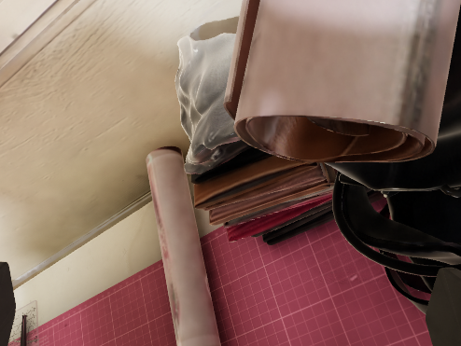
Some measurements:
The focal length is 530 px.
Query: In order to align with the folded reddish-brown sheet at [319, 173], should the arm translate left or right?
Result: right
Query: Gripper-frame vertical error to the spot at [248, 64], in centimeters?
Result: up 1.5 cm
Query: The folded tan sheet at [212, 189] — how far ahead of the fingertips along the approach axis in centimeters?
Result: 28.5 cm
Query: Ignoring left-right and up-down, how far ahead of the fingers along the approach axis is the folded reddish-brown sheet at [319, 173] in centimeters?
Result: 25.4 cm
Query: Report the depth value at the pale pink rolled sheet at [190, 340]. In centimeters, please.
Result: 47.9 cm
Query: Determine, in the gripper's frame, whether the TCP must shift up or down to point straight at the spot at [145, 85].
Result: down
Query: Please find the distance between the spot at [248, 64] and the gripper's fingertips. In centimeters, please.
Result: 10.6 cm
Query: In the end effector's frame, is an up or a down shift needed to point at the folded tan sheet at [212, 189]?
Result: down
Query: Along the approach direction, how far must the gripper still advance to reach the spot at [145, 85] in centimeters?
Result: 42.2 cm
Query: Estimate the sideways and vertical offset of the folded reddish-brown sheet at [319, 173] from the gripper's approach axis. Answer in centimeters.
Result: right 9.0 cm; down 11.7 cm
